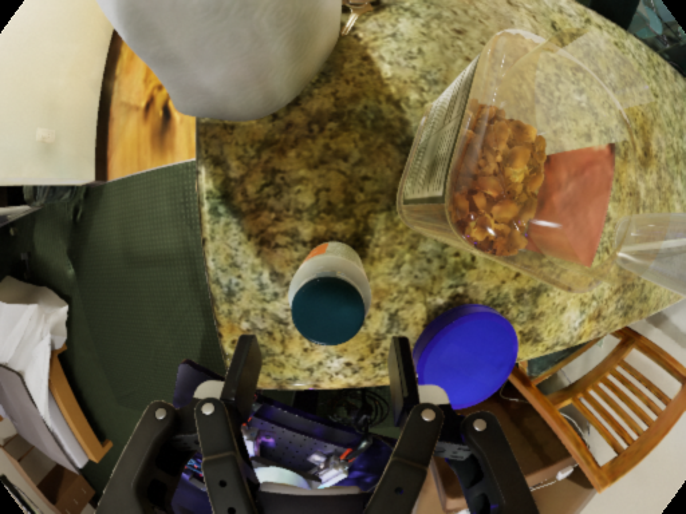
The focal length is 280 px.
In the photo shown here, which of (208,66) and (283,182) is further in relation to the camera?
(283,182)

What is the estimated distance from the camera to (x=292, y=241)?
24.1cm

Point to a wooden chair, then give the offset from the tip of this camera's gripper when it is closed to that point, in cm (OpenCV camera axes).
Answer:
(528, 371), offset (58.9, 31.8, 56.7)

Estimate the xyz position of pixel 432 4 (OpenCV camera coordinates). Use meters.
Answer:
(0.092, -0.261, 0.198)

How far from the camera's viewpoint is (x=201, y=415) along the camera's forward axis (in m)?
0.078

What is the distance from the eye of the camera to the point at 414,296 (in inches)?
9.87

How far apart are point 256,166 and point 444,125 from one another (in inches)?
6.30

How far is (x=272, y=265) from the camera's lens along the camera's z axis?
245 mm

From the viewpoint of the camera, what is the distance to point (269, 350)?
260mm

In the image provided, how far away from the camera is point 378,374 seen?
0.265 meters

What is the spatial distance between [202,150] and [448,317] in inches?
10.78

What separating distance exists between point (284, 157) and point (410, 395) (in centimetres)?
20.7

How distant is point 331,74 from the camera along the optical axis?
215 mm

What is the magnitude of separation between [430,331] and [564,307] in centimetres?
18.0

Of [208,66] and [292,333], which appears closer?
[208,66]

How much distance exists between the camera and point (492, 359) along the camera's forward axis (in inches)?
9.44

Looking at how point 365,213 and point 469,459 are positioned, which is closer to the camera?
point 469,459

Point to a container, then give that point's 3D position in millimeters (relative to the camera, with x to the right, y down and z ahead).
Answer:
(527, 110), at (58, -46, 67)

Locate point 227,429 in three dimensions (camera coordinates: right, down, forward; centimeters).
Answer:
(-3.8, 5.7, 7.6)
